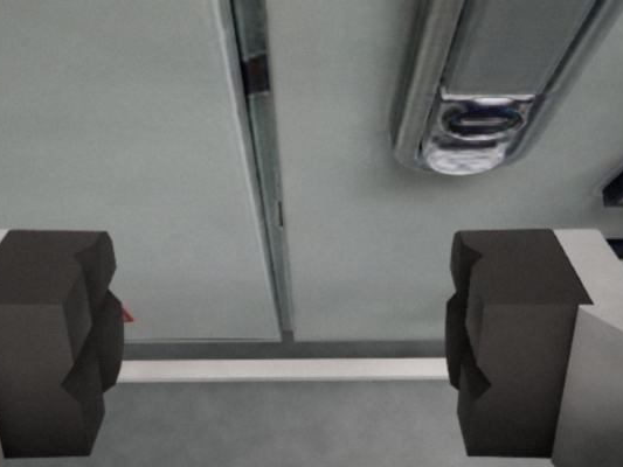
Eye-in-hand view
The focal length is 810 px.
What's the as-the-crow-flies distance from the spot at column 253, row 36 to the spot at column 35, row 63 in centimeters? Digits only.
3.9
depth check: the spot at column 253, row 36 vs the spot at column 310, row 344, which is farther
spot at column 310, row 344
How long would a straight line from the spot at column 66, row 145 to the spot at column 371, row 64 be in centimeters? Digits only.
7.4
